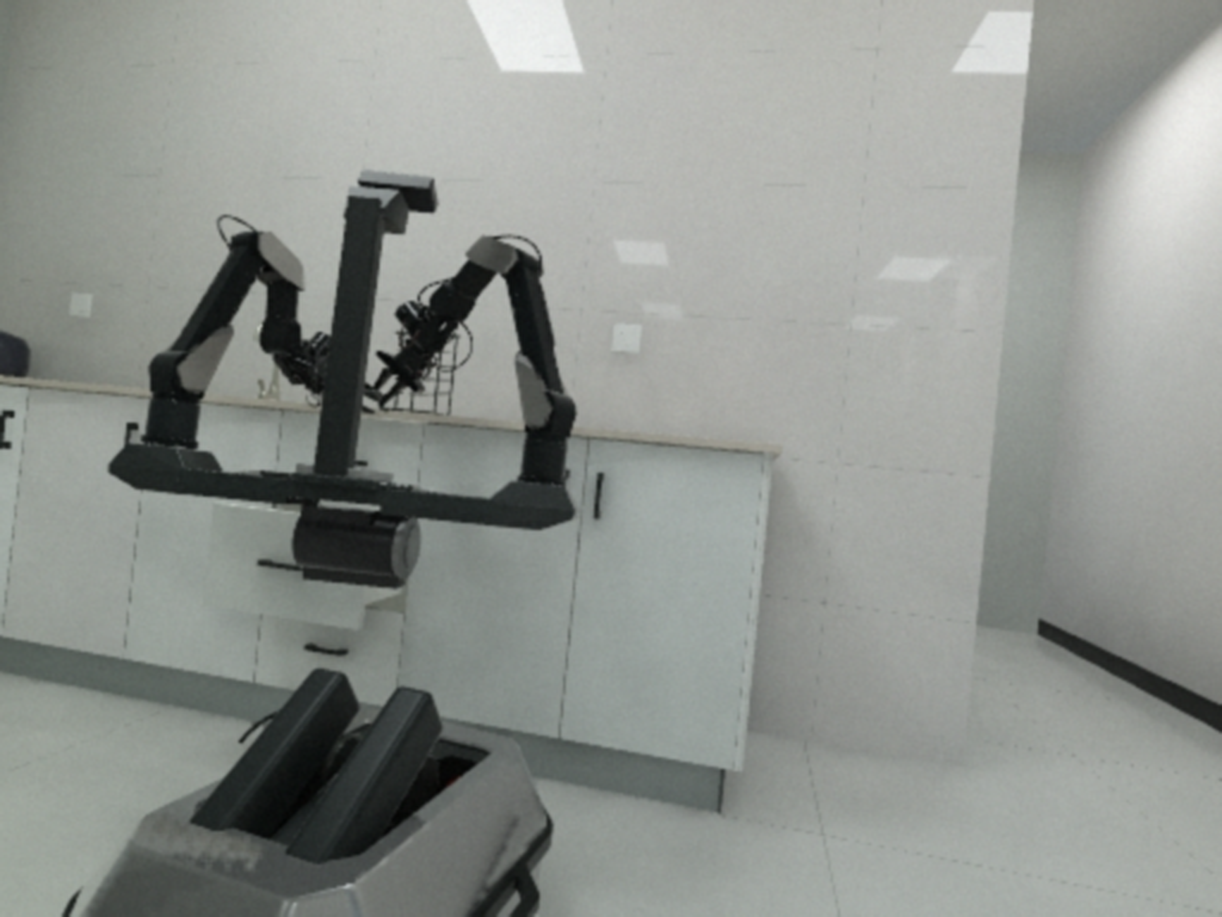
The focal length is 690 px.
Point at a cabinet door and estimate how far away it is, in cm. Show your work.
Position in the image: (681, 567)
Endpoints: (646, 754), (677, 446)
Size in the image = sqrt((677 - 646)^2 + (754 - 446)^2) = 310 px
Real size ≈ 66.4 cm
Distance = focal length * real size / size in the image = 690 * 66.4 / 310 = 147.8 cm
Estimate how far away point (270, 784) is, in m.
0.861
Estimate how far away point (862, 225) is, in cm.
199.1
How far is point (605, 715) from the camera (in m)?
1.512
